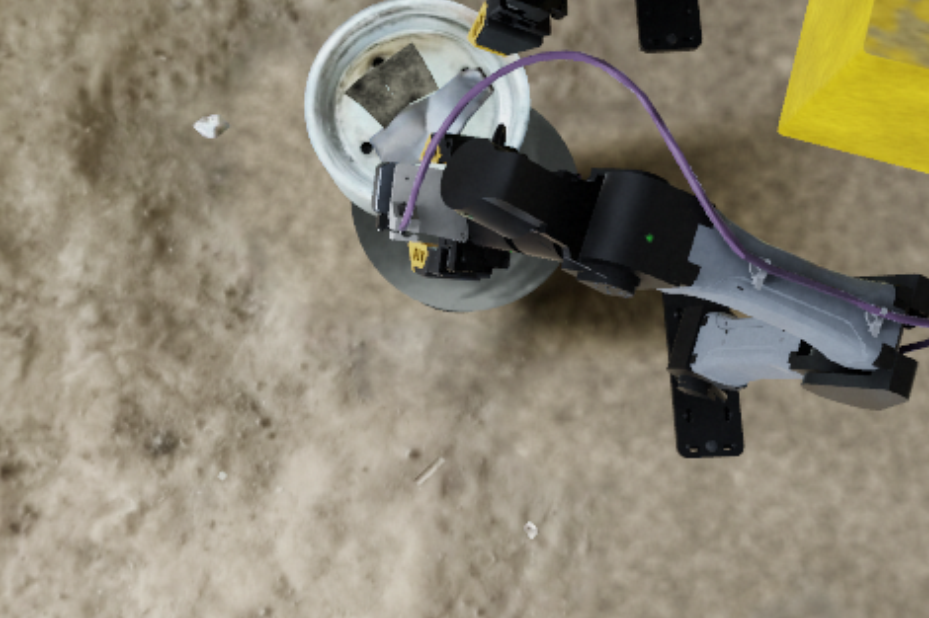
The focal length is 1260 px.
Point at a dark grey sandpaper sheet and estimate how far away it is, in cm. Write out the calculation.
Position in the image: (376, 87)
Endpoints: (364, 109), (426, 63)
Apparent span = sqrt((426 - 364)^2 + (109 - 63)^2) = 77 px
Physical span ≈ 7.3 cm
Distance = focal length * physical span / apparent span = 1260 * 7.3 / 77 = 119.5 cm
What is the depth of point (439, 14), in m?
1.16
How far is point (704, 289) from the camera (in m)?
0.89
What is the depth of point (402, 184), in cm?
99.0
